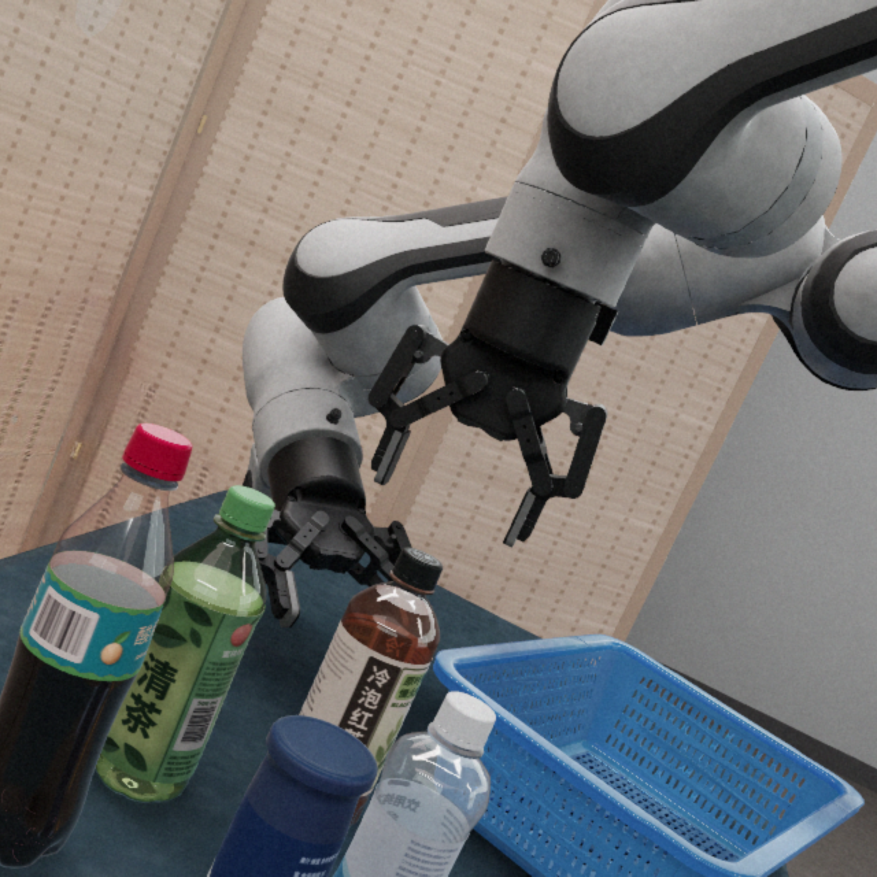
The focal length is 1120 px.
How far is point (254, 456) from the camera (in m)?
0.94
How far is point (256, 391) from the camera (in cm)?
96.5
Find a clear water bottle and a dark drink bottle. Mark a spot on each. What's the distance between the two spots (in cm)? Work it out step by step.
Clear water bottle: at (420, 837), depth: about 58.4 cm
Dark drink bottle: at (43, 709), depth: about 55.8 cm
Gap in the image plane: about 20.3 cm
Depth gap = 58.4 - 55.8 = 2.6 cm
Distance = sqrt(gap in the image plane^2 + depth gap^2) = sqrt(20.3^2 + 2.6^2) = 20.5 cm
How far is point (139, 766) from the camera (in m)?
0.68
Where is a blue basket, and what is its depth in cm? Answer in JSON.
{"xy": [613, 670], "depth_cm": 107.4}
